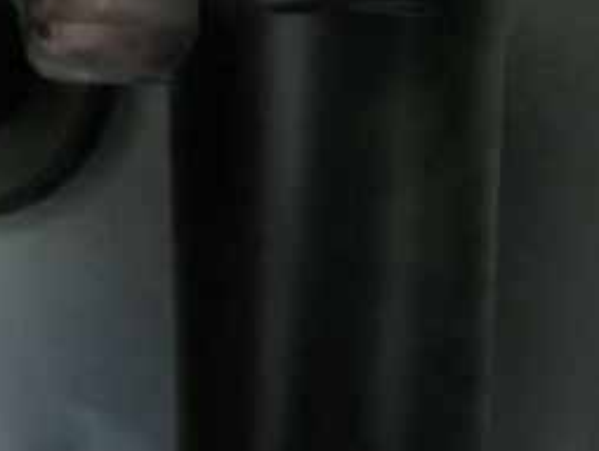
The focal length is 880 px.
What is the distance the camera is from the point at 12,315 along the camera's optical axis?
156mm

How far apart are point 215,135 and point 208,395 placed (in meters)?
0.028

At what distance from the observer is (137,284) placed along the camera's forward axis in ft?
0.503

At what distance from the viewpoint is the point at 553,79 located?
5.71 inches

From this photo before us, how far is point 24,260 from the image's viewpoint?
0.155 metres

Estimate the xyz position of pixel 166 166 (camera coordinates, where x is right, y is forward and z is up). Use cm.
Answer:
(-2.3, 15.1, 1.0)

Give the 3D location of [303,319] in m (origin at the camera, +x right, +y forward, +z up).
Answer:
(0.000, 0.090, -0.010)

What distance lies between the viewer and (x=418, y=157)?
9.0 cm

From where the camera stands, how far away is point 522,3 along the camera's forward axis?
14.5 centimetres

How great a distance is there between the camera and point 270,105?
3.52 inches

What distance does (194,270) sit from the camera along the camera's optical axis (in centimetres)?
9.7

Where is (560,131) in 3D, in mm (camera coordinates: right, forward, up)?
(42, 145, 15)

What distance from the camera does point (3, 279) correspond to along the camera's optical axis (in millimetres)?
155

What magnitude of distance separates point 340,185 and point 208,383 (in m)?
0.026
